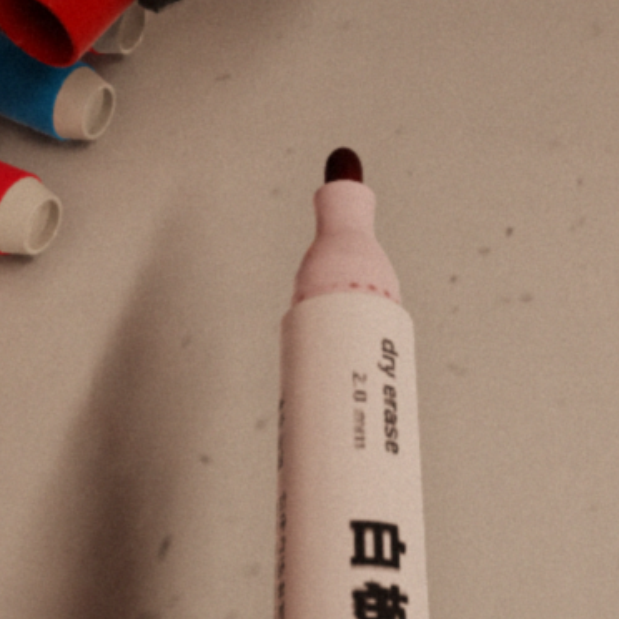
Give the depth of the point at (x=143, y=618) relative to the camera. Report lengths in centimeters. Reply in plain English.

The camera is separated from the point at (x=143, y=618) by 16.6 cm.

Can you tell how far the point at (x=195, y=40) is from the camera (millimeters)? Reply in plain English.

In this image, the depth of the point at (x=195, y=40) is roughly 230 mm.

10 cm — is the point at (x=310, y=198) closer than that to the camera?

Nope.

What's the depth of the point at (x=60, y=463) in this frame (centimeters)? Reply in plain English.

The z-distance from the camera to the point at (x=60, y=463) is 18.0 cm.

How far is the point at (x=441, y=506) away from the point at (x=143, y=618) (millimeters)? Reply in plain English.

The distance separating the point at (x=441, y=506) and the point at (x=143, y=618) is roughly 50 mm.

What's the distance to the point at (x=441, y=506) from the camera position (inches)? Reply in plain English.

The range from the camera to the point at (x=441, y=506) is 6.9 in.

